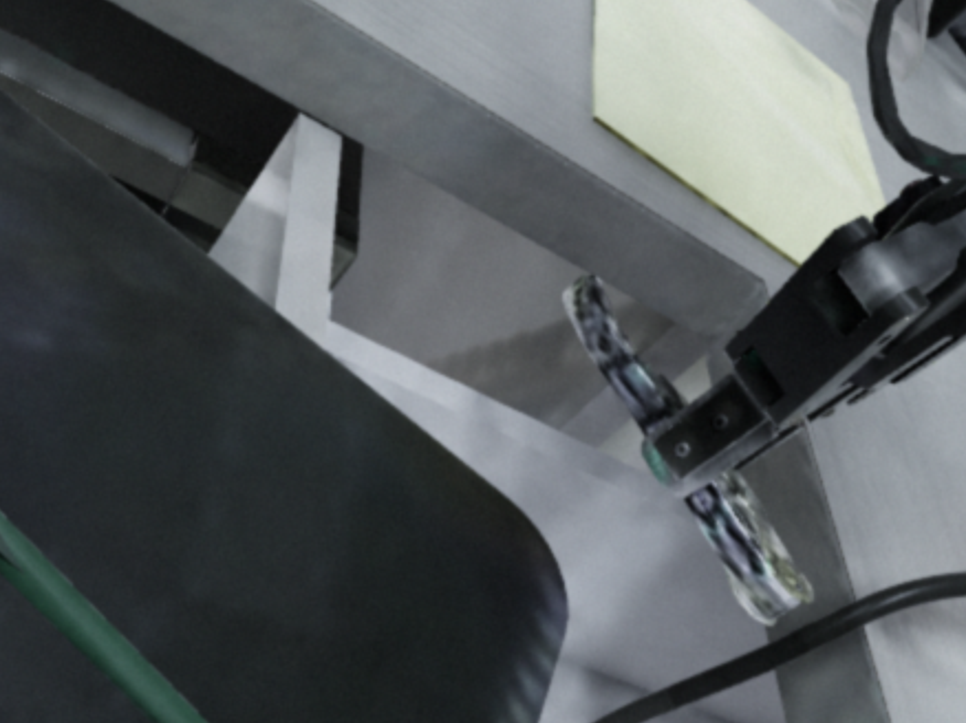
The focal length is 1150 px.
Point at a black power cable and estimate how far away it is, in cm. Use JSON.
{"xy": [810, 640], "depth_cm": 37.3}
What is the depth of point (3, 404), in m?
0.20
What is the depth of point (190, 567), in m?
0.21
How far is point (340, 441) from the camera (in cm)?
25.1
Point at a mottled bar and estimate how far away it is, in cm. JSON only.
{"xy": [744, 534], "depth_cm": 33.0}
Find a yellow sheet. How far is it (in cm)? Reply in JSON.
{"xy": [706, 115], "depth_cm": 55.4}
